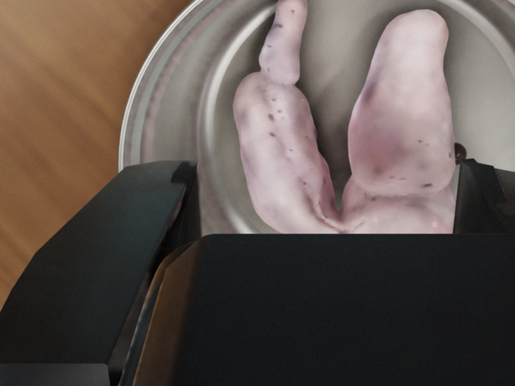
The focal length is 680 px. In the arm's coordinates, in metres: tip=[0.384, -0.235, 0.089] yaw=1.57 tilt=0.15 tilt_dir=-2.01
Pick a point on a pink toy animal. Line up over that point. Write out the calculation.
Pink toy animal: at (289, 198)
Spot straight below the gripper: (352, 91)
Error right in the picture ≈ -0.012 m
Error up in the picture ≈ -0.019 m
Picture right, in the arm's axes = (cos(yaw), sin(yaw)) = (cos(1.57), sin(1.57)) = (0.001, 1.000)
Picture up, in the arm's axes = (-sin(yaw), cos(yaw)) = (-1.000, 0.001)
Move = error right * picture right + error up * picture up = -0.012 * (0.001, 1.000) + (-0.019) * (-1.000, 0.001) = (0.019, -0.012) m
Target = tip + move = (0.384, -0.235) + (0.019, -0.012) = (0.403, -0.247) m
Distance to move = sqrt(0.019^2 + (-0.012)^2) = 0.022 m
Lined up already (within 0.02 m)? 0.022 >= 0.02, so no
